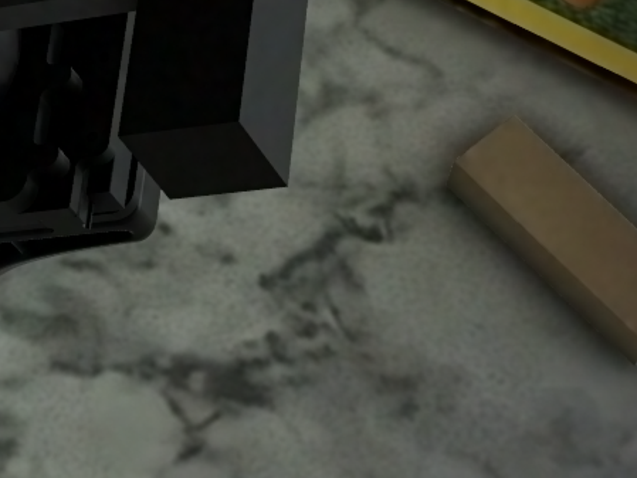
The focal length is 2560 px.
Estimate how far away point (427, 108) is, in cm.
75.8
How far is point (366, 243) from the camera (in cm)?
73.7
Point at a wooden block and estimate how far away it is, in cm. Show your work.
Location: (622, 282)
Opposite edges: (537, 272), (606, 201)
Span in the image = √((606 - 537)² + (272 - 201)²) = 99 px
Physical span ≈ 2.8 cm
Distance = focal length × physical span / span in the image = 2560 × 2.8 / 99 = 72.4 cm
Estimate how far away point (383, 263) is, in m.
0.734
